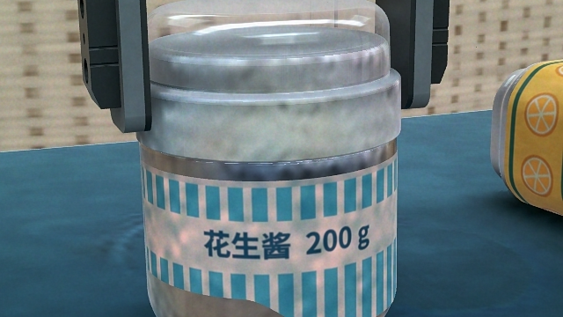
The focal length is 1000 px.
Tell me the distance from the viewpoint to the spot at pixel 399,4. (in centimeters)
26.7
Which one is farther, camera-wise: the spot at pixel 486,179 or the spot at pixel 3,291?
spot at pixel 486,179
Measure how far the spot at pixel 481,158 and the spot at pixel 12,232 are from each other. (in centimeters)
22.0
The spot at pixel 527,266 is less than 50cm from camera, true? (yes/no)
yes
